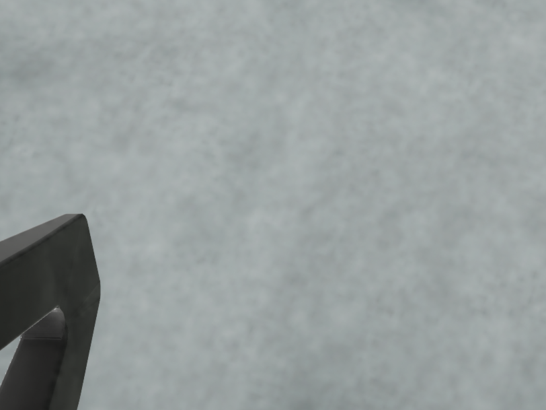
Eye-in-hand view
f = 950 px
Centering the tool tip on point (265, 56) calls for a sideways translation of 1.1 inches to the left.
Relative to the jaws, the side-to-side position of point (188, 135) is 1.7 inches to the left.
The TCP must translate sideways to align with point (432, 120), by 0.2 inches to the right.
